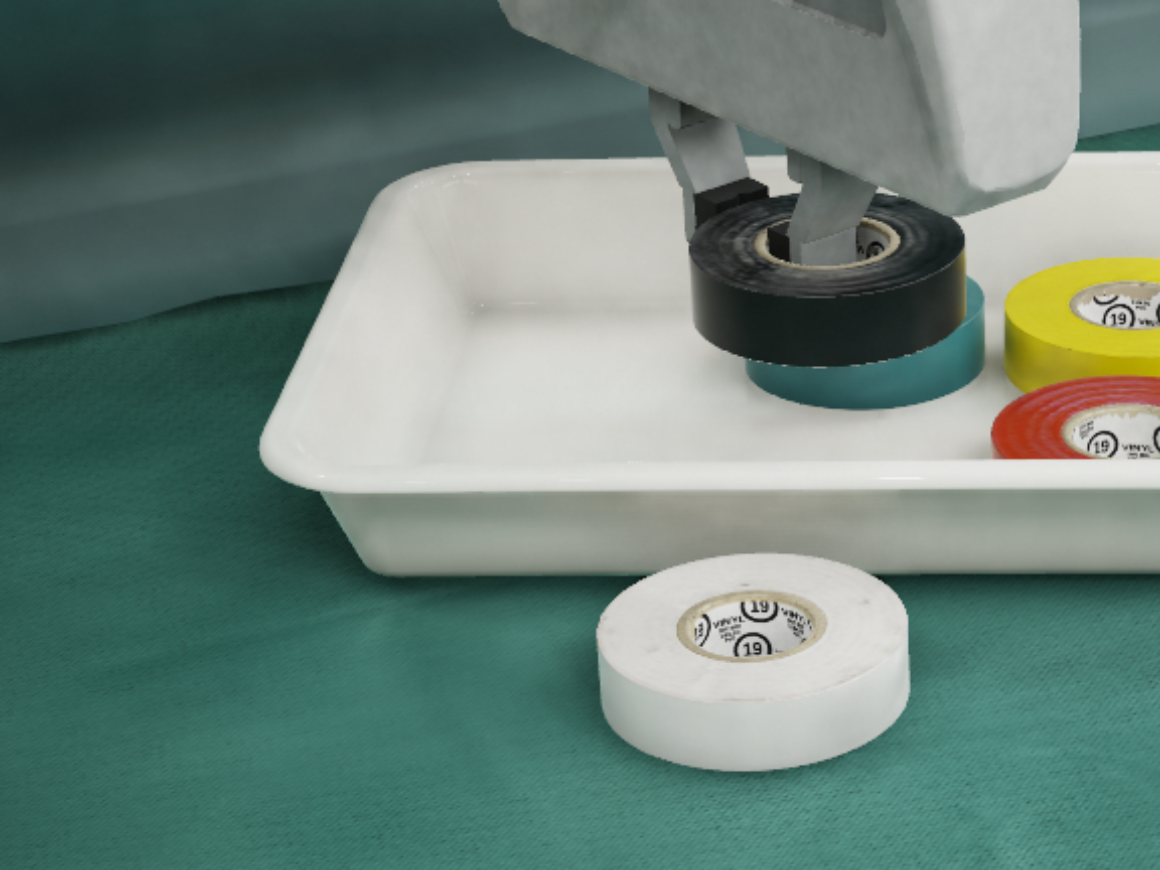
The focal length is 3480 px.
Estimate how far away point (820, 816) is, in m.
0.811
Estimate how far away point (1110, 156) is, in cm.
106.4
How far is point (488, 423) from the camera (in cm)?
100.6
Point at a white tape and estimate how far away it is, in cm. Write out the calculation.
Pixel: (818, 679)
Edge pixels: (598, 667), (907, 657)
Size in pixels = √((907 − 598)² + (667 − 657)²) = 309 px
True size ≈ 7.5 cm
Distance = focal length × true size / size in pixels = 3480 × 7.5 / 309 = 84.5 cm
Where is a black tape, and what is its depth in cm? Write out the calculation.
Pixel: (866, 325)
Edge pixels: (691, 280), (966, 280)
Size in pixels = 966 − 691 = 275 px
True size ≈ 6.9 cm
Distance = focal length × true size / size in pixels = 3480 × 6.9 / 275 = 87.3 cm
